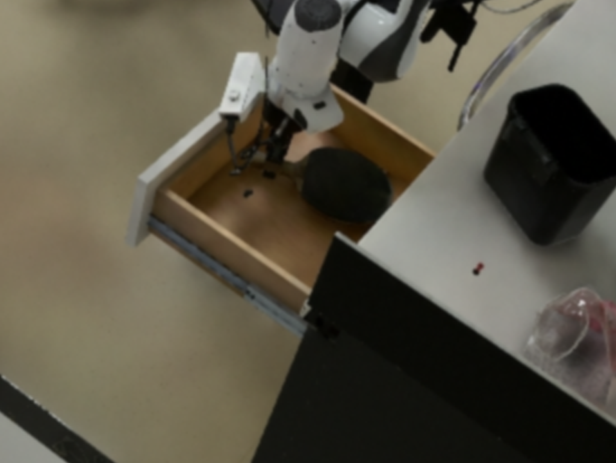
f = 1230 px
Between the black paddle located at (342, 187) and the plastic bag located at (562, 319), the distance is 2 feet.
The 3D distance between the spot at pixel (268, 348) and the spot at pixel (578, 118) comes to 3 feet.
Comparing the black bin located at (566, 183) and the black paddle located at (342, 187), the smaller distance from the camera belongs to the black bin.
The estimated distance from the spot at pixel (118, 187) to the black bin located at (566, 183) is 5 feet.
From the spot at pixel (192, 75) to the spot at pixel (584, 223) it is 5 feet.
The depth of the spot at pixel (584, 223) is 6 feet.
Given the spot at pixel (118, 187) and the plastic bag located at (562, 319), the farther one from the lens is the spot at pixel (118, 187).
